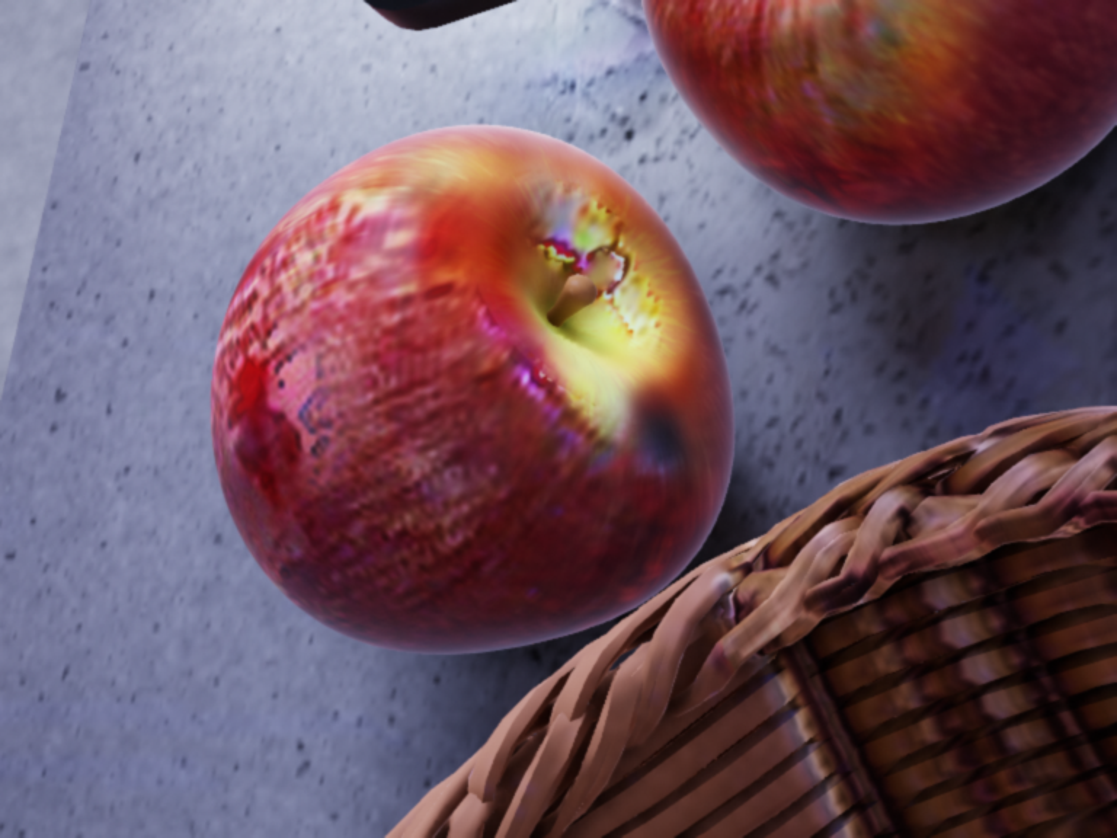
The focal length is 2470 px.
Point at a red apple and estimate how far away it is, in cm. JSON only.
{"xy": [575, 425], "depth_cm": 32.8}
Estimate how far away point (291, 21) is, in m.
0.458
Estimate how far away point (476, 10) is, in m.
0.234
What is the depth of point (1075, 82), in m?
0.335
